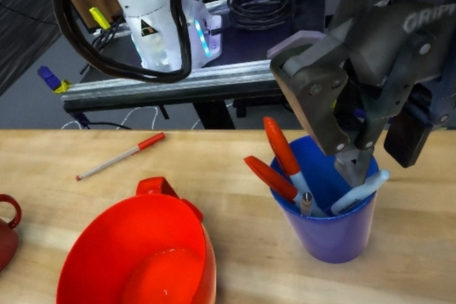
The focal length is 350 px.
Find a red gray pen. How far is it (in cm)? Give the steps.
Location: (114, 160)
Endpoints: (75, 179), (138, 147)
Size in the image = √((138 − 75)² + (179 − 147)²) = 71 px
Real size ≈ 10.4 cm
Distance from the camera = focal length × real size / size in the image = 350 × 10.4 / 71 = 51.3 cm
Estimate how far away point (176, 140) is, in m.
0.501
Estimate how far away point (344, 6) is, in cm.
14.3
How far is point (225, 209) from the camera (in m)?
0.391
